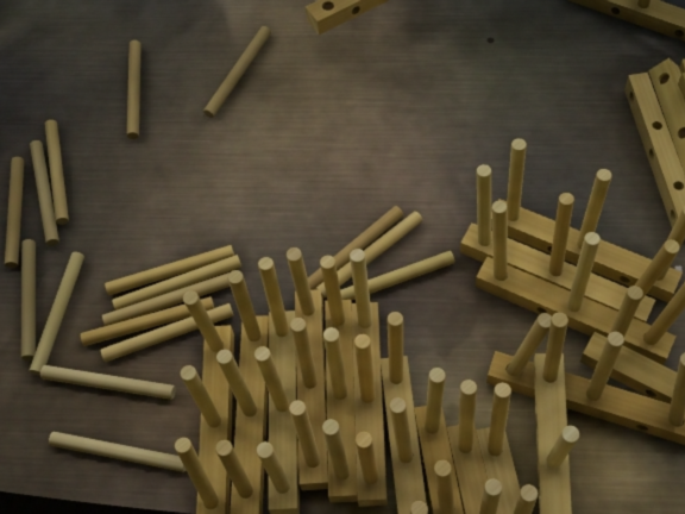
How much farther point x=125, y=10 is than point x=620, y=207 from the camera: 125 mm.
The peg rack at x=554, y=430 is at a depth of 621 mm.
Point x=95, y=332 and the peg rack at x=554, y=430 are 315 mm apart.
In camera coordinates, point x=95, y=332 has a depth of 693 mm.
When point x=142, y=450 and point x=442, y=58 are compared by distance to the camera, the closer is point x=142, y=450.
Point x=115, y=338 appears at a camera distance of 701 mm.
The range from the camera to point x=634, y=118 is 759 mm.
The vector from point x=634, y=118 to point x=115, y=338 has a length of 416 mm.
